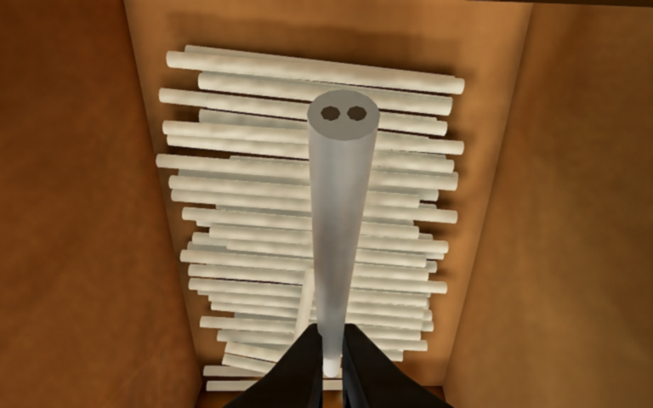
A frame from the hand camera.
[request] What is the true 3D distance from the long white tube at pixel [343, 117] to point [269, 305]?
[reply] 0.183 m.
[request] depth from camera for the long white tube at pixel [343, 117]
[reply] 0.029 m.
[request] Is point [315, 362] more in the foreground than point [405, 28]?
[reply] Yes.
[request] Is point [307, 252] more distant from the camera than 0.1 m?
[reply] Yes.
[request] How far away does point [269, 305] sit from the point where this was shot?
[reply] 0.199 m.
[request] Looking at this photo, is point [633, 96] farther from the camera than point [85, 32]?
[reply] No.
